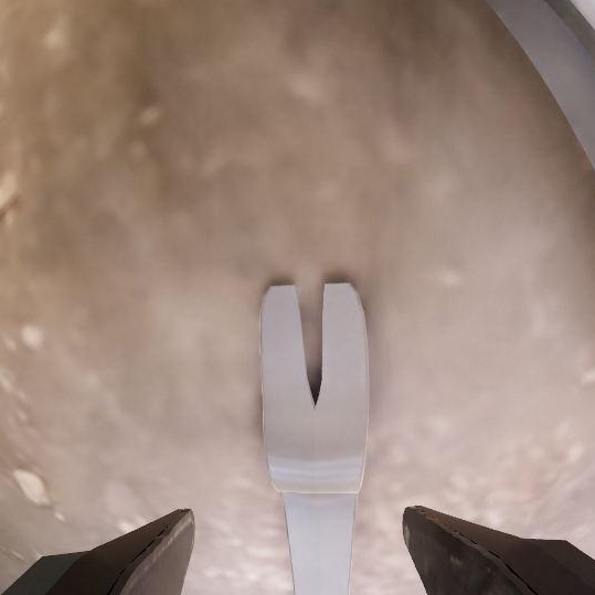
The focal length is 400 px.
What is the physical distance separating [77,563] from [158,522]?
2.2cm

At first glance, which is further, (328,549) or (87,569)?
(328,549)

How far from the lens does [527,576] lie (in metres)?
0.03

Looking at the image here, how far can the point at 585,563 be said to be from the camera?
31 millimetres

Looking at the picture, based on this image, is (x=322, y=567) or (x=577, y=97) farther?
(x=322, y=567)

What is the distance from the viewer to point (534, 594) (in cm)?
2.8

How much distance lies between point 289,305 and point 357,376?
0.02 metres

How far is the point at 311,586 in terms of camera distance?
117 mm

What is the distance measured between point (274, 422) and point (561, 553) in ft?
0.23

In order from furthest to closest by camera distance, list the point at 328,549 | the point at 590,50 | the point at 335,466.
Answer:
the point at 328,549 > the point at 335,466 > the point at 590,50

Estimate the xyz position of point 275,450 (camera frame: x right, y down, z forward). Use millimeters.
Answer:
(-5, 37, 91)

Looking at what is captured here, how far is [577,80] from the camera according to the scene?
4.8 centimetres

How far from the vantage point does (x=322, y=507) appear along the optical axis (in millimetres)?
104

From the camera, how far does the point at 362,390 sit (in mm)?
92

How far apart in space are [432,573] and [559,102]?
0.273 ft

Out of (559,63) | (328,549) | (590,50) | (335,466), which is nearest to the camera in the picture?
(590,50)

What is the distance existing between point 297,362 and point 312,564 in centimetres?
7.7

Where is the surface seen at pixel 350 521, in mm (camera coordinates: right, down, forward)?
(17, 66, 105)

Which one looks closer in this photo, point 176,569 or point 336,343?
point 176,569

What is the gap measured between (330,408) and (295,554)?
0.203 feet

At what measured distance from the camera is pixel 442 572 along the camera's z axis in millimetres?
48

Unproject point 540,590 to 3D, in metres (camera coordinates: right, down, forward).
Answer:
(0.026, 0.029, 0.028)

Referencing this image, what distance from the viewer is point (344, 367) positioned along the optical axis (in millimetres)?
91
